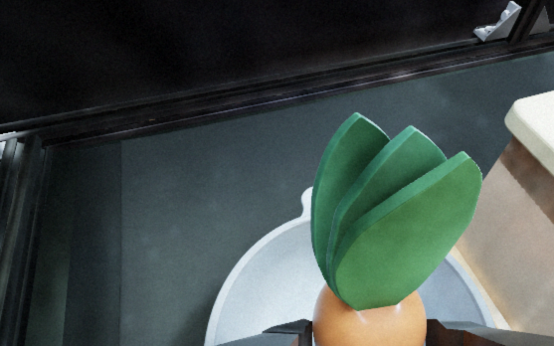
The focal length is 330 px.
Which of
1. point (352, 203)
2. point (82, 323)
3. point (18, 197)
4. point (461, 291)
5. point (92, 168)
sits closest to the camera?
point (352, 203)

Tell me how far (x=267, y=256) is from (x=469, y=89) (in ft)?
0.849

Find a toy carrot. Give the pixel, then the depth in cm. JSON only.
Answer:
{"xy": [412, 204], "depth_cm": 6.0}

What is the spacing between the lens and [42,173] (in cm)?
26.2

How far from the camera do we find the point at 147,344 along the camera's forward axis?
183 mm

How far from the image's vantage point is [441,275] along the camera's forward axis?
0.499ft

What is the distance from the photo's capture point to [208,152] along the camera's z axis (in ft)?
0.891

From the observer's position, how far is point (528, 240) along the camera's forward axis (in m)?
0.136

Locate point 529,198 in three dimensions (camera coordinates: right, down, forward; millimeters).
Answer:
(109, 11, 131)

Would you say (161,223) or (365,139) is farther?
(161,223)

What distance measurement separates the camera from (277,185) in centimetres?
24.5

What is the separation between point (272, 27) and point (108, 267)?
204 mm

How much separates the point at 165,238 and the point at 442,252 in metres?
0.187

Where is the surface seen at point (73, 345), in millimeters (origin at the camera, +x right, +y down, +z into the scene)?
(-108, 93, 188)

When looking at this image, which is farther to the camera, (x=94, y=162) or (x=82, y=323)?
(x=94, y=162)

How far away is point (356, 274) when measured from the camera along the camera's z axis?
0.079 meters

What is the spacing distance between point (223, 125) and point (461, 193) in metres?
0.247

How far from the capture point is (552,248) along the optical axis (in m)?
0.124
